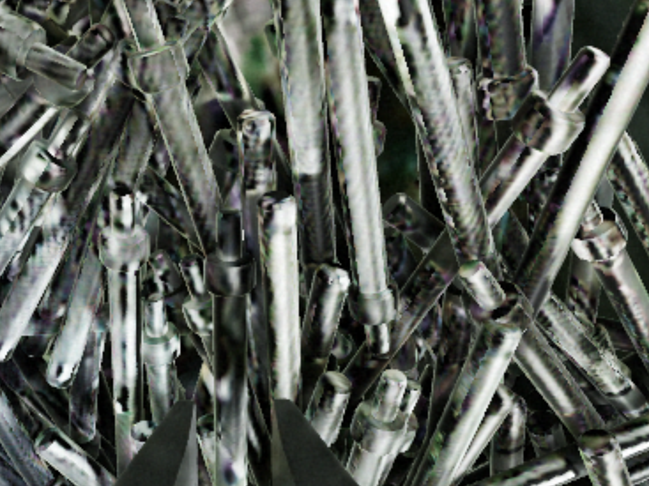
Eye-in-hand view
Prompt: Which of the point at column 292, row 30 and the point at column 490, row 417 is the camera farther from?
Response: point at column 490, row 417

Prompt: Which of the point at column 200, row 326 and the point at column 186, row 439 is the camera farther from?
Response: point at column 200, row 326

Prompt: Which of the grey metal rod @ column 25, row 45 and the point at column 419, row 310 is the camera farther from?
Response: point at column 419, row 310

